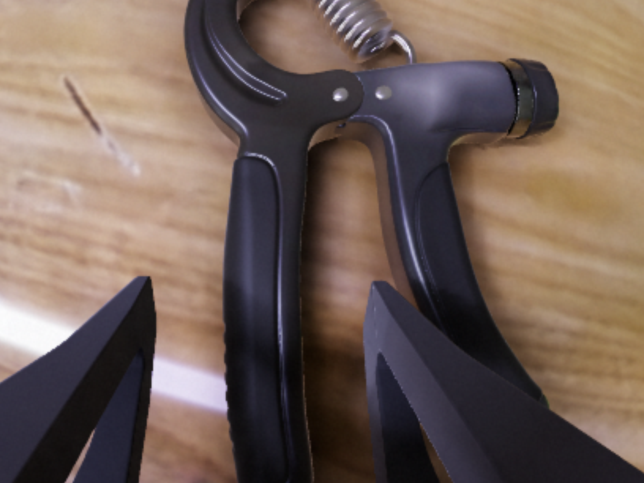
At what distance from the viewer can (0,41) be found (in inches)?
5.94

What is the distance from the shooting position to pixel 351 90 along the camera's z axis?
140mm

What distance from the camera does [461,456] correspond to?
6.6cm

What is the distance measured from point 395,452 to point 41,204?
115mm

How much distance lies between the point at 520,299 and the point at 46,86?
15.3 centimetres

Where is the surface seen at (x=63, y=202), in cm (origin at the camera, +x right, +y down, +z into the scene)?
(-7.2, -1.1, 15.0)

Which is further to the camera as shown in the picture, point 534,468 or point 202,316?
point 202,316

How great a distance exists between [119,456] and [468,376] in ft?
0.203

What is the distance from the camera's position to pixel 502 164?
166mm

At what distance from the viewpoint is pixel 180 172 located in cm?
15.4

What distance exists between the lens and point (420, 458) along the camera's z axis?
3.96 inches

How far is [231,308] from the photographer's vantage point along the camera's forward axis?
0.133 m

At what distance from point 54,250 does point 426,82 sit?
110mm

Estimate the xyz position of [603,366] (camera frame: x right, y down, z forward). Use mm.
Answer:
(90, 39, 165)

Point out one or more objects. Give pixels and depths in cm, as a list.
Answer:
- black grip strengthener (417,223): 13.8 cm

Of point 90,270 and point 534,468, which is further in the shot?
point 90,270

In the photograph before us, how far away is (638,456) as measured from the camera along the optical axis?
0.165 metres
